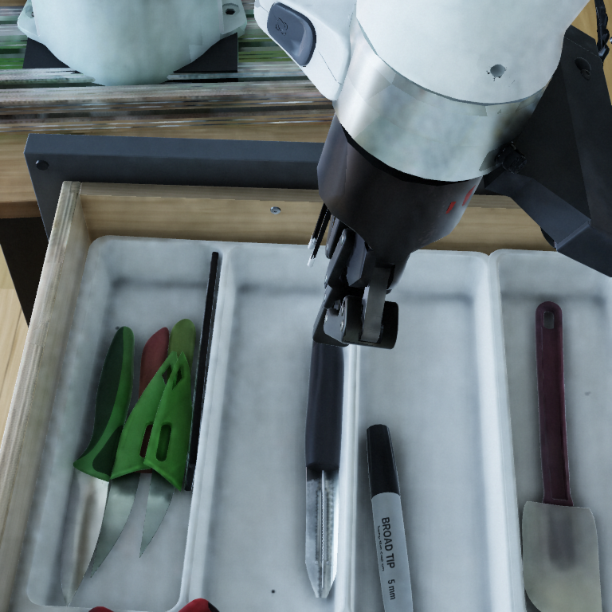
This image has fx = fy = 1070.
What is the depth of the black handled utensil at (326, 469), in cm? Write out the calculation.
Physical size ≈ 2.2 cm
Edges: (305, 468), (339, 470)
Size in the image = √((339 − 305)² + (470 − 468)²) = 34 px
Distance = focal length × physical size / size in the image = 1070 × 2.2 / 34 = 69.2 cm
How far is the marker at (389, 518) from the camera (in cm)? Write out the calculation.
Physical size ≈ 1.8 cm
Edges: (373, 520), (402, 517)
Size in the image = √((402 − 373)² + (520 − 517)²) = 29 px
Distance = focal length × physical size / size in the image = 1070 × 1.8 / 29 = 66.4 cm
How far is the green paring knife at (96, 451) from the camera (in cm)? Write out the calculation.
Physical size ≈ 19.3 cm
Edges: (63, 599), (125, 326)
Size in the image = √((125 − 63)² + (599 − 326)²) = 280 px
Distance = focal length × physical size / size in the image = 1070 × 19.3 / 280 = 73.8 cm
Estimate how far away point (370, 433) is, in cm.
70.1
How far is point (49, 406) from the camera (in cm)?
67.7
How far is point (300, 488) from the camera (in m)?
0.693
